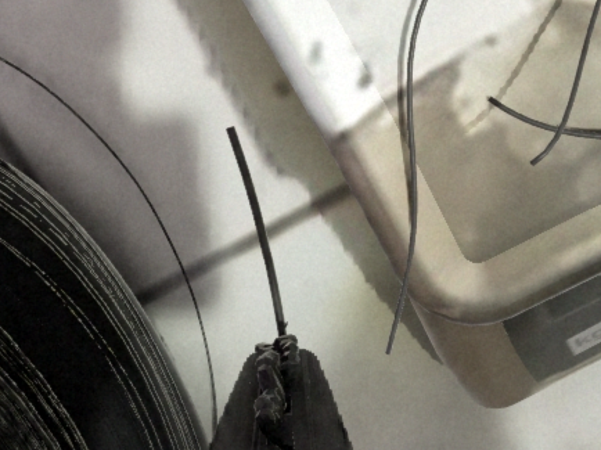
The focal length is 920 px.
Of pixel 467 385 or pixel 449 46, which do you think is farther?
pixel 467 385

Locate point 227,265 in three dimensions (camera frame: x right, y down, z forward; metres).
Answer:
(-0.027, 0.015, 0.336)

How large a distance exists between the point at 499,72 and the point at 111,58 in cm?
17.0

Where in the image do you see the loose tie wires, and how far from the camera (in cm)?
(562,123), 16.0 cm

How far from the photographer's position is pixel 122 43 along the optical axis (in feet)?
1.026

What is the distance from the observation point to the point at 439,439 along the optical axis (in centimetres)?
35.6

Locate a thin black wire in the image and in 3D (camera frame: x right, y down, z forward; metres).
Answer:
[254,204], at (-0.005, -0.002, 0.106)

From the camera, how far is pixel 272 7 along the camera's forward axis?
0.180 metres

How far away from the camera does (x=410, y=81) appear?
0.587 ft

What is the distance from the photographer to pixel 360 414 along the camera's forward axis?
35.3cm

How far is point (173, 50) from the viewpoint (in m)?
0.313

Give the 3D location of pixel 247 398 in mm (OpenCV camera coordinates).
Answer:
(-6, 18, 96)

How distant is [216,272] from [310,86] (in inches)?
6.38

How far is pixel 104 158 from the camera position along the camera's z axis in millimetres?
324

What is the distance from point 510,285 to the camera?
7.65 inches

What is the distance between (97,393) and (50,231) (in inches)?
2.13

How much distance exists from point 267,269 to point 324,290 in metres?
0.231
